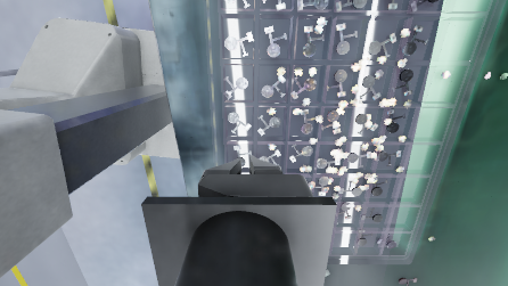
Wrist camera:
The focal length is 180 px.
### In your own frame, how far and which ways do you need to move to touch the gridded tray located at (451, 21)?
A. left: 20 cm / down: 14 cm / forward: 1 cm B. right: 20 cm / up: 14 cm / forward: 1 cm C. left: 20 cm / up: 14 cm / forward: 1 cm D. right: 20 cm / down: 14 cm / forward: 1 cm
B

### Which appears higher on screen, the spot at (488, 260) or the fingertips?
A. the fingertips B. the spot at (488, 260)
A

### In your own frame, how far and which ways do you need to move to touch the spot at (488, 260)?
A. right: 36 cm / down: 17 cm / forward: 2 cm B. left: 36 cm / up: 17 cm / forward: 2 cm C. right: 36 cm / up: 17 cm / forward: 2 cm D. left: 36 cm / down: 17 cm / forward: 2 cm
A

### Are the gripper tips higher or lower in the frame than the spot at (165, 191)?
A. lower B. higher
B

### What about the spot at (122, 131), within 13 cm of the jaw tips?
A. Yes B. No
B

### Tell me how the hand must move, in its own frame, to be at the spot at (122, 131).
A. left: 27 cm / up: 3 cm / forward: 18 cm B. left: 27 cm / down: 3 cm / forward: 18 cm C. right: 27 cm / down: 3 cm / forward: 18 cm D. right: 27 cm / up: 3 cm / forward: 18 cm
B

